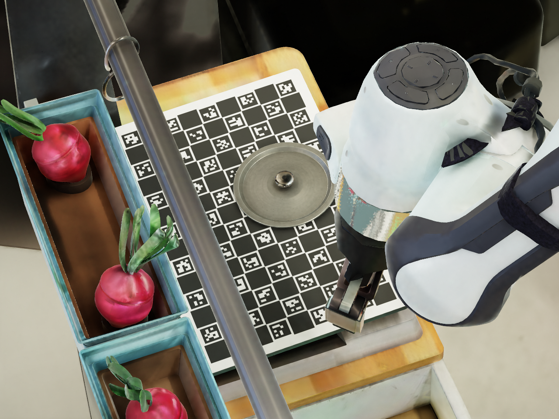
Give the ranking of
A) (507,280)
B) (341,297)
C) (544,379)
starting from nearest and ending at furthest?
1. (507,280)
2. (341,297)
3. (544,379)

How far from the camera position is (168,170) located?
1.53m

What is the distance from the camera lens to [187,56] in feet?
9.24

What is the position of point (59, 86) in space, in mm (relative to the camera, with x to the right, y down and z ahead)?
(-210, -117, 2096)

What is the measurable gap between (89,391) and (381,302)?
575mm

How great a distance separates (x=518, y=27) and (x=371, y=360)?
0.88 meters

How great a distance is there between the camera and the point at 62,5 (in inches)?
79.13

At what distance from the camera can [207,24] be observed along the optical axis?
2.77 meters

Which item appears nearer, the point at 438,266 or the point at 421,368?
the point at 438,266

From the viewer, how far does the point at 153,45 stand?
2.79 metres

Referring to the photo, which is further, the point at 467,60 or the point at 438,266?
the point at 467,60

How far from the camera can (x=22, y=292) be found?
2770 mm

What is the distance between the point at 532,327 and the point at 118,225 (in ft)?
2.83

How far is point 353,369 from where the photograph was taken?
2.02 m

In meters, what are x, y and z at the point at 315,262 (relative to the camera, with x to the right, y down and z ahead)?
(0.033, 0.050, 2.040)

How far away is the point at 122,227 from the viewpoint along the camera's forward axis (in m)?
1.86

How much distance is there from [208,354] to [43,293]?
2.656 feet
